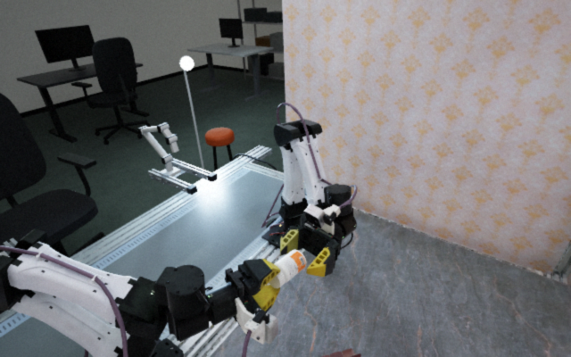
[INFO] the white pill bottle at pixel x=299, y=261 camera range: 64 centimetres
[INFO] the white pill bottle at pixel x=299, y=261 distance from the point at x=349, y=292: 33 centimetres
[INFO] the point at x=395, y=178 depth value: 115 centimetres
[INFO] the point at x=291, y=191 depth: 98 centimetres
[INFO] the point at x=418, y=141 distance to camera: 104 centimetres
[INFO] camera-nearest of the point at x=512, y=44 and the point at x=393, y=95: The point at x=512, y=44
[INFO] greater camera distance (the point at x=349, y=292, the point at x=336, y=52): The point at x=336, y=52
